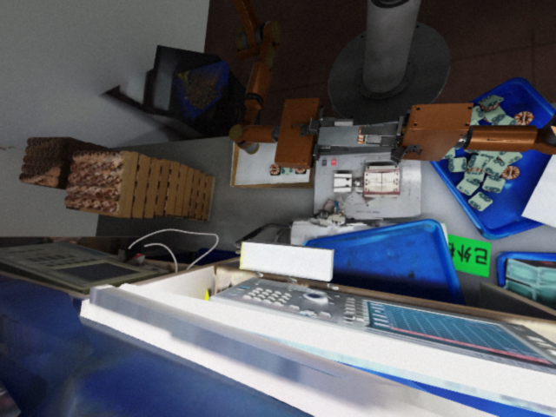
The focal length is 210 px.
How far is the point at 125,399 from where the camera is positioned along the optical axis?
0.168m

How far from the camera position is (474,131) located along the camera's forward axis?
367mm

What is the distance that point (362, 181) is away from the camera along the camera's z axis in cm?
56.0

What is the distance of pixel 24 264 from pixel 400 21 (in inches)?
46.92

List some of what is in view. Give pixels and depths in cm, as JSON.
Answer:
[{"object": "coil", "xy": [496, 169], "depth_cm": 51.3}, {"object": "blue plastic tray", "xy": [488, 224], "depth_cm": 52.2}, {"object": "grey tester fixture", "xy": [337, 181], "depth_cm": 58.0}]

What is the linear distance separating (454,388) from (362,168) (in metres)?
0.499

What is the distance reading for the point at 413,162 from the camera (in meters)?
0.547

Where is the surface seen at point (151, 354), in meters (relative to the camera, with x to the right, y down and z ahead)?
(-0.119, 0.137, 0.199)

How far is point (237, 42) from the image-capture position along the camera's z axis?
674 mm

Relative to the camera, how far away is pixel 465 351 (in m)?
0.202

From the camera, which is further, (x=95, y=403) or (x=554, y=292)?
(x=554, y=292)

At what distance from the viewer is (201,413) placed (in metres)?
0.156

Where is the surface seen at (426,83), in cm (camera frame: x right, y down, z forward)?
(68.3, -57.1, 97.1)

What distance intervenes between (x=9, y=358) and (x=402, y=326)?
431 mm

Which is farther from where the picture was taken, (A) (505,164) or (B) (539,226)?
(A) (505,164)

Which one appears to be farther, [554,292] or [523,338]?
[554,292]

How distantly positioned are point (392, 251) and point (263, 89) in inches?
22.02

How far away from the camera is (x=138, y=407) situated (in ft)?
0.534
